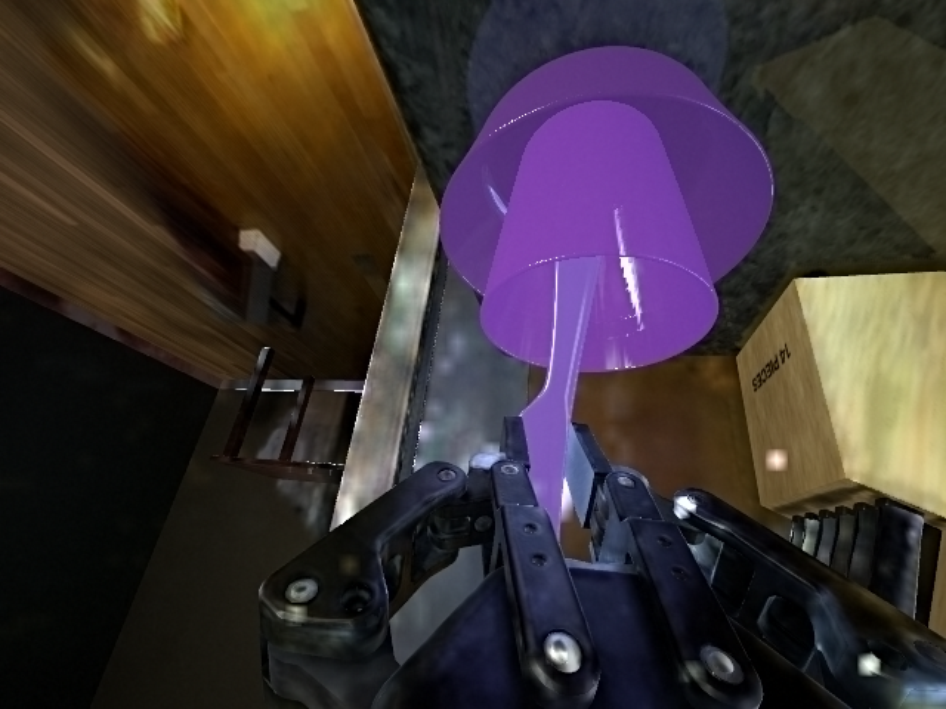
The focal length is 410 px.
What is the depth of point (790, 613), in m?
0.10
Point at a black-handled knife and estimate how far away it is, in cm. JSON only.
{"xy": [897, 538], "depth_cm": 16.9}
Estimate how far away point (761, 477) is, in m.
0.27
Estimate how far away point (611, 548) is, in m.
0.11
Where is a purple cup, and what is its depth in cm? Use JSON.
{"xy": [560, 210], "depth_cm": 12.1}
